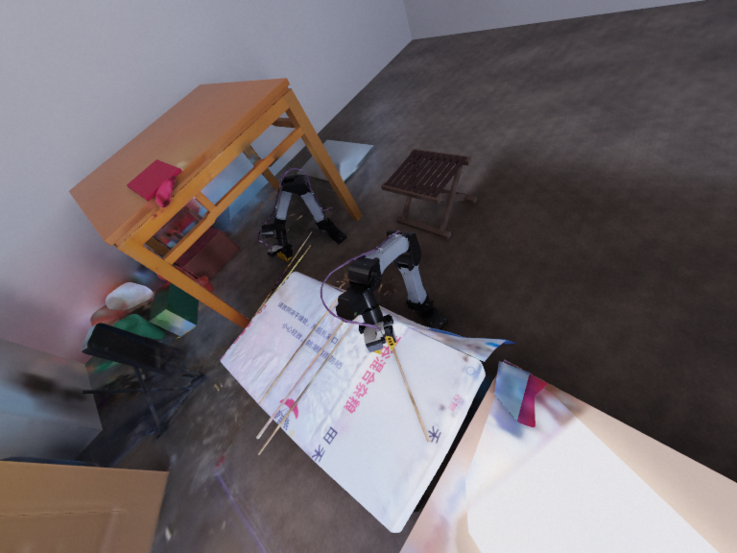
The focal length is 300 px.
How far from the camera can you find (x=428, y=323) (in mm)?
1259

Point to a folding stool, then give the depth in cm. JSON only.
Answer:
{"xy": [419, 193], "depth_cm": 135.0}

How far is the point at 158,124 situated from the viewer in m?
1.60

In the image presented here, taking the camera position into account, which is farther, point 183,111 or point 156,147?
point 183,111

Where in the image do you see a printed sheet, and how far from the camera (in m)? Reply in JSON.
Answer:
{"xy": [455, 341], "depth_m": 0.905}

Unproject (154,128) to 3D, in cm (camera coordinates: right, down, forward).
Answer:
(-112.8, -78.0, 159.6)

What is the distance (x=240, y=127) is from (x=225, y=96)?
39.8cm

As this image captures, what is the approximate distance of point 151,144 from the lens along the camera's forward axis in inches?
56.59

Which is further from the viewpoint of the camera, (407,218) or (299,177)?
(407,218)

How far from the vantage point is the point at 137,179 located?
3.852 feet

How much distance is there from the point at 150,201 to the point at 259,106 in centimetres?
54.3

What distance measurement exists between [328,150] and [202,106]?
1040mm

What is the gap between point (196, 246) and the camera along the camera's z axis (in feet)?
6.44

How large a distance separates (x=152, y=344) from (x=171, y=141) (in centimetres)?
93.2

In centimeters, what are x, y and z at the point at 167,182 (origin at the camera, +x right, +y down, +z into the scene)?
(-69.4, -32.3, 104.8)

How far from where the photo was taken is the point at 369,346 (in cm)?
78.6

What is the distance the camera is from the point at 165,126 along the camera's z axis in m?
1.53

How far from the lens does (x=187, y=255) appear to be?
193.6 cm

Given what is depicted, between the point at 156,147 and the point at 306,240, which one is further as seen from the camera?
the point at 306,240
